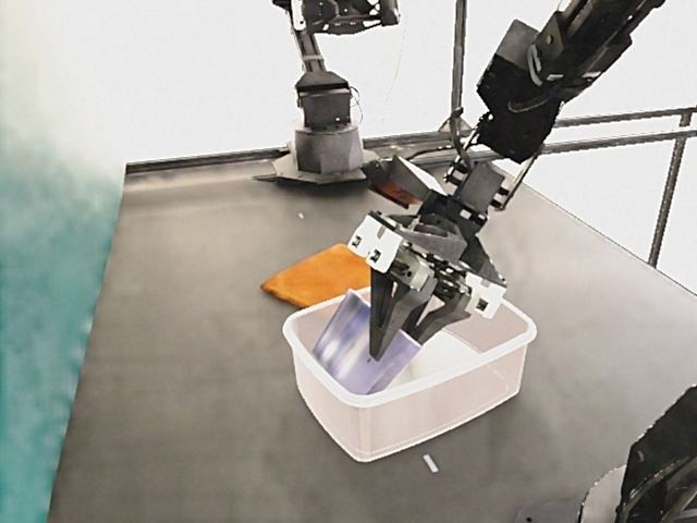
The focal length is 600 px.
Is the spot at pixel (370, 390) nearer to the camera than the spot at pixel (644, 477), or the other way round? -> spot at pixel (644, 477)
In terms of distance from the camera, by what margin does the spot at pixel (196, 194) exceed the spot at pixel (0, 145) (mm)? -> 496
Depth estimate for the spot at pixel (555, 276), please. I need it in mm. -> 773
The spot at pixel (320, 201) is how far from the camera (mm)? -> 1031
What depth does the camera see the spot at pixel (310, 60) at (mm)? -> 1124
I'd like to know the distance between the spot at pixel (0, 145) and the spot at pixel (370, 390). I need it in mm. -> 401
